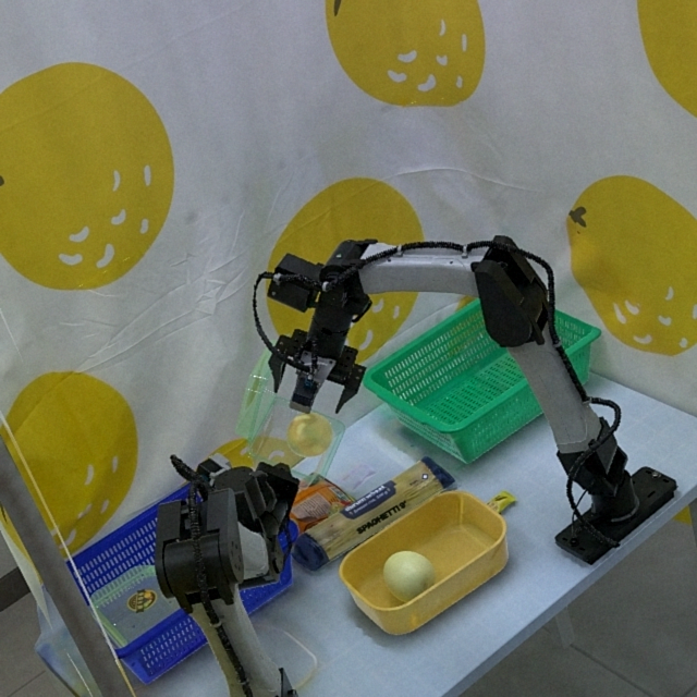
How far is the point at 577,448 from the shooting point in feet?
6.676

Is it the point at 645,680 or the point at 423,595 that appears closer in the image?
the point at 423,595

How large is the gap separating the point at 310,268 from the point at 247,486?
1.109 ft

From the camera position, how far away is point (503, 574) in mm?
2113

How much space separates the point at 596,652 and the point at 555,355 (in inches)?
45.30

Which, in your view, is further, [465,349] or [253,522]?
[465,349]

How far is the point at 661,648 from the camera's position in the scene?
9.498ft

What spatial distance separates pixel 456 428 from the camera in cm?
225.4

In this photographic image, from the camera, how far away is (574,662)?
2.927 m

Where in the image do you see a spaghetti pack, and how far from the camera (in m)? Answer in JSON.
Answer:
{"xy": [322, 542], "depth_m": 2.223}

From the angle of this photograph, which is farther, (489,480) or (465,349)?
(465,349)

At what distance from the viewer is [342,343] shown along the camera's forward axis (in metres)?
2.110

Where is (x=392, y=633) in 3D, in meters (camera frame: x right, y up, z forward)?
(0.063, -0.409, 2.063)

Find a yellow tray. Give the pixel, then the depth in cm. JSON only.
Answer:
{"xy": [440, 529], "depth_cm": 220.8}

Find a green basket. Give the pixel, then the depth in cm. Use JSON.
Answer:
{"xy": [454, 438], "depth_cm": 229.3}

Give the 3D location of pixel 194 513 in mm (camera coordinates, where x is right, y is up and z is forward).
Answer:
(-176, -188, 1641)

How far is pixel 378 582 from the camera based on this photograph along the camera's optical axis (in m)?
2.167

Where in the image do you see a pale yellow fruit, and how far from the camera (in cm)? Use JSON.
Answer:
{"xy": [305, 438], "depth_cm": 221.5}

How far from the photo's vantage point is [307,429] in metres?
2.222

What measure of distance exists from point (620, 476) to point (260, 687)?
62.8 cm

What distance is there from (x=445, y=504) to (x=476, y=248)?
45.7 centimetres
